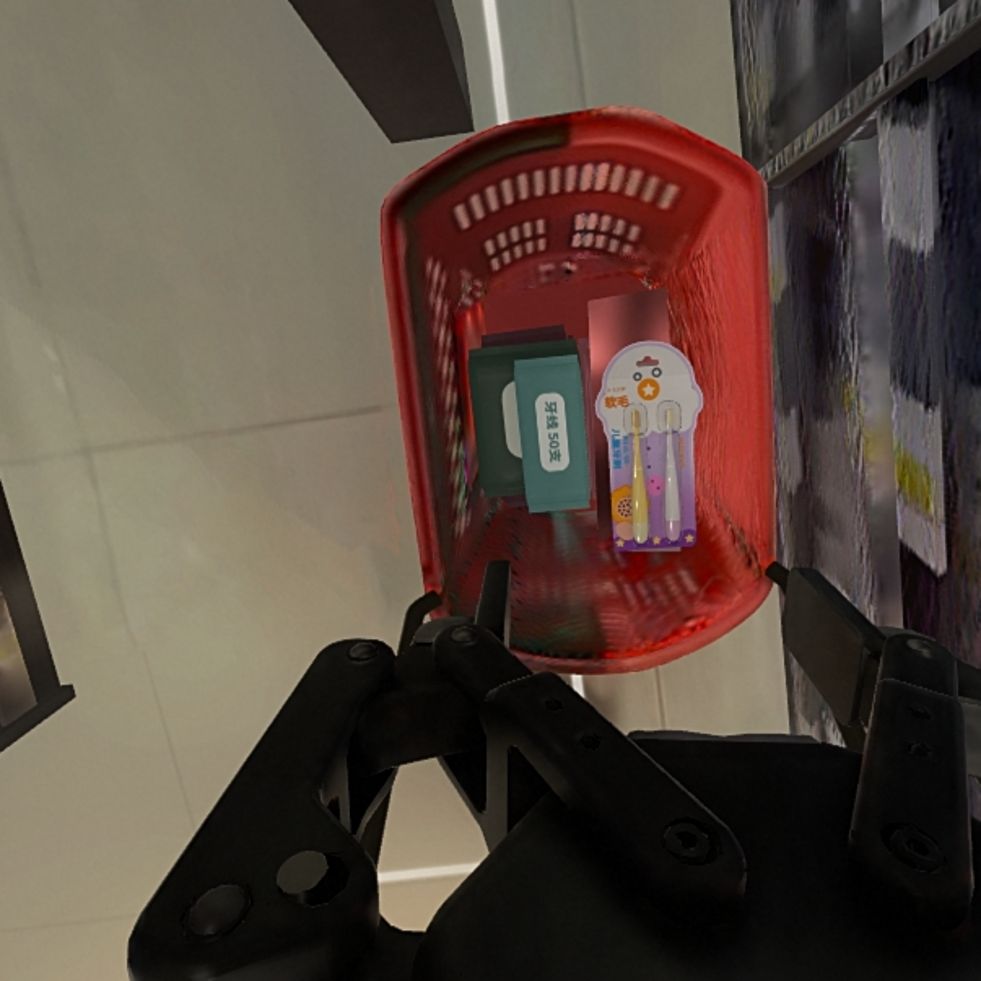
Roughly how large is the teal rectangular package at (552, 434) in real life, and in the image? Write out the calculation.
Physical size ≈ 17.0 cm
Edges: (545, 358), (560, 510)
Apparent size = √((560 − 545)² + (510 − 358)²) = 153 px
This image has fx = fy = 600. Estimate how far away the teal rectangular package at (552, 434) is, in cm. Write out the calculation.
Distance from the camera = focal length × physical size ÷ apparent size = 600 × 17.0 ÷ 153 = 66.7 cm
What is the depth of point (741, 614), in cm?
54.8
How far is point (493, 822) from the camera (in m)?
0.097
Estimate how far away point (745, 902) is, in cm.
6.6
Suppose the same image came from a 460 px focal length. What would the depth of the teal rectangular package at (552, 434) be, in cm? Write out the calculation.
Distance from the camera = focal length × physical size ÷ apparent size = 460 × 17.0 ÷ 153 = 51.1 cm
